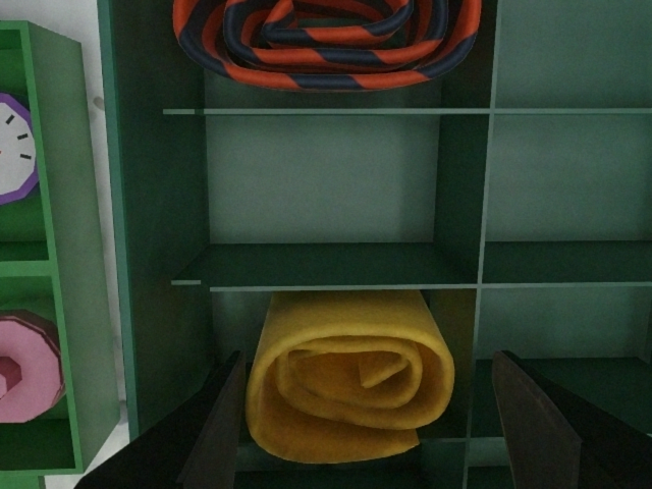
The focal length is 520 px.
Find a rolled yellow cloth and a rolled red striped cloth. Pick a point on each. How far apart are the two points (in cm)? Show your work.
Rolled yellow cloth: pixel (379, 348), depth ≈ 18.1 cm
Rolled red striped cloth: pixel (342, 53), depth ≈ 16.9 cm
Gap across the image ≈ 9.9 cm
Depth gap = 18.1 - 16.9 = 1.2 cm
Straight-line distance = sqrt(gap across the image^2 + depth gap^2) = sqrt(9.9^2 + 1.2^2) = 10.0 cm
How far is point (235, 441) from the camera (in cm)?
16.8
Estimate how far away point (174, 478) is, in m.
0.11
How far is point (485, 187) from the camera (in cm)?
17.6
